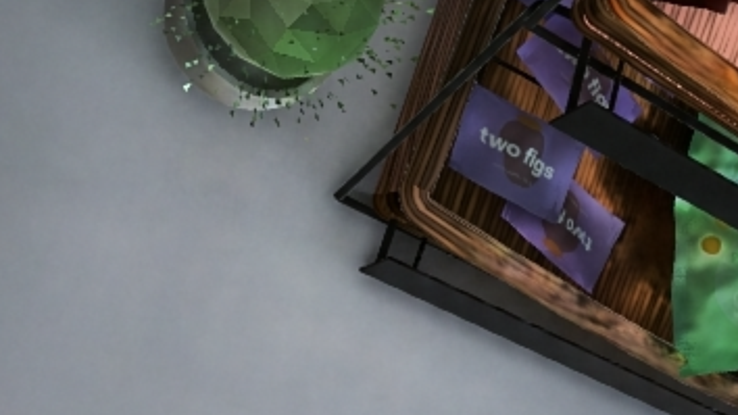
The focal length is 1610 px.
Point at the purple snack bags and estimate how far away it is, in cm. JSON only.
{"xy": [501, 157], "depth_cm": 81.3}
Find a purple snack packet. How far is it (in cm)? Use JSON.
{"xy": [586, 220], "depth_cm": 85.5}
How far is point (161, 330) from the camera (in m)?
0.753
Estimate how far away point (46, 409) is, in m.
0.721
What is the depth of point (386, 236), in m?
0.804
